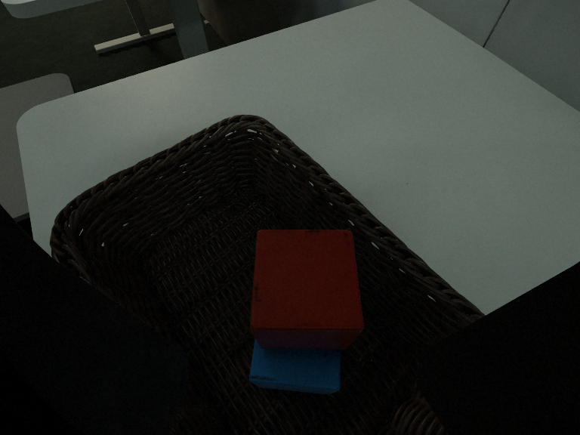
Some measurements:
farther object (the red cube at [306, 300] | the blue cube at [300, 373]): the blue cube
3D distance between the blue cube at [300, 373] and the red cube at [306, 300]: 5.6 cm
the spot at [281, 192] vs the spot at [409, 146] nearer camera: the spot at [281, 192]
straight-line distance the spot at [186, 182] to the spot at [238, 257]: 8.2 cm
depth of the spot at [350, 319]: 13.1 cm
